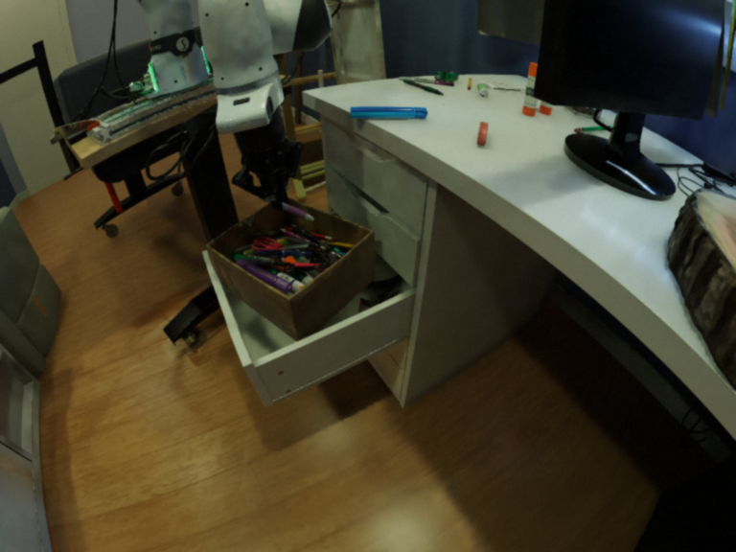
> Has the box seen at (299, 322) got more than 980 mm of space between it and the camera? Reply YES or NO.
NO.
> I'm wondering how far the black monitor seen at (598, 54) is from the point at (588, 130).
385 mm.
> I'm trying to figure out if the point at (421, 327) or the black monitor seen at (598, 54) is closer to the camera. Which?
The black monitor seen at (598, 54).
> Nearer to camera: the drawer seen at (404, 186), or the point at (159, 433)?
The drawer seen at (404, 186).
